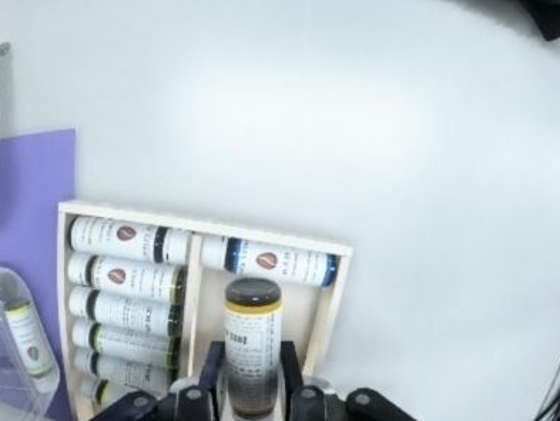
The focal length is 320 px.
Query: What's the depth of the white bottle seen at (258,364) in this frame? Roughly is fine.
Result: 11 centimetres
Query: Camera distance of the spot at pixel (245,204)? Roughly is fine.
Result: 20 centimetres
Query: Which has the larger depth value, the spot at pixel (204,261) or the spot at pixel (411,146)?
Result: The spot at pixel (411,146)
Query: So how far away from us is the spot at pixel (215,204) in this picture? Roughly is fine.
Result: 19 centimetres
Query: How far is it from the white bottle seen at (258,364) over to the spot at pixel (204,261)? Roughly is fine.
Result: 7 centimetres
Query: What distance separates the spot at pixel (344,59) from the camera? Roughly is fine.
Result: 19 centimetres
